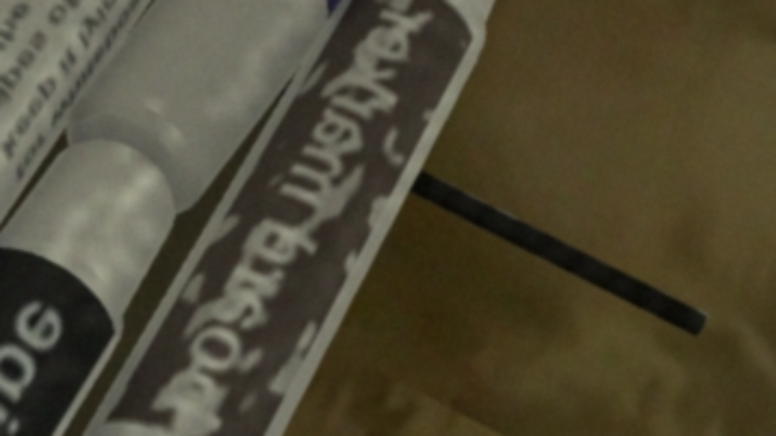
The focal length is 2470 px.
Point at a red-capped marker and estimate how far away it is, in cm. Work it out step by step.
Pixel: (373, 107)
Endpoints: (245, 159), (383, 236)
Size in the image = sqrt((383 - 245)^2 + (236 - 159)^2) = 158 px
Actual size ≈ 1.7 cm
Distance = focal length * actual size / size in the image = 2470 * 1.7 / 158 = 26.6 cm
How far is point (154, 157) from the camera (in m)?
0.266
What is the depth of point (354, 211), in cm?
26.6
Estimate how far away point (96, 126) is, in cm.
26.7
